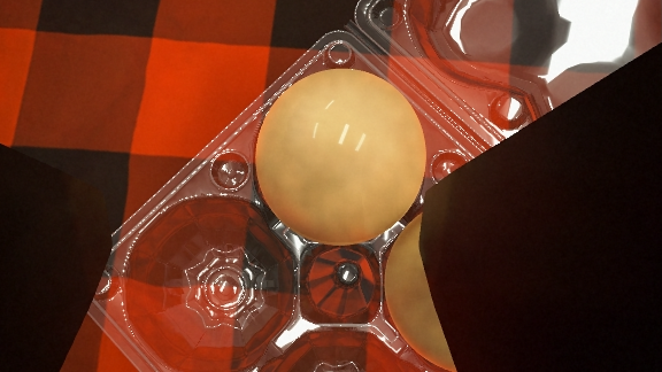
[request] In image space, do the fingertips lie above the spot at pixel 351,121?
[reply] no
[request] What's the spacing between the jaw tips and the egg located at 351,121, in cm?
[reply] 4.1 cm
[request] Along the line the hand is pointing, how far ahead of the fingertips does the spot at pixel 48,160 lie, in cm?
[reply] 9.4 cm
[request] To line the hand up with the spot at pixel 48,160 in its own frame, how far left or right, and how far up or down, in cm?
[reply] left 7.5 cm, then down 4.5 cm
